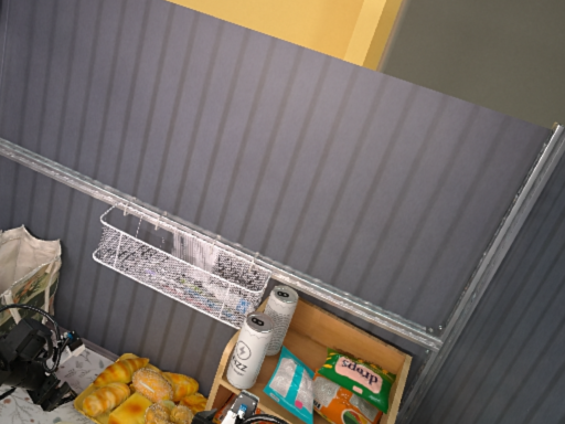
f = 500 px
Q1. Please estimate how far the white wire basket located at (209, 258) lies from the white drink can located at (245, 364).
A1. My estimate is 28.3 cm.

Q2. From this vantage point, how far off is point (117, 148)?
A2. Around 115.3 cm.

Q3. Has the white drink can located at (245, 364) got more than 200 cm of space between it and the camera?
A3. No.

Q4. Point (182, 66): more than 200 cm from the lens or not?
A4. No.

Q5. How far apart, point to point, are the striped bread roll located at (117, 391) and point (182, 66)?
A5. Straight line: 77.2 cm.

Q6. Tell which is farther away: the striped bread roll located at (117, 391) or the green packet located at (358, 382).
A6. The striped bread roll is the farther one.

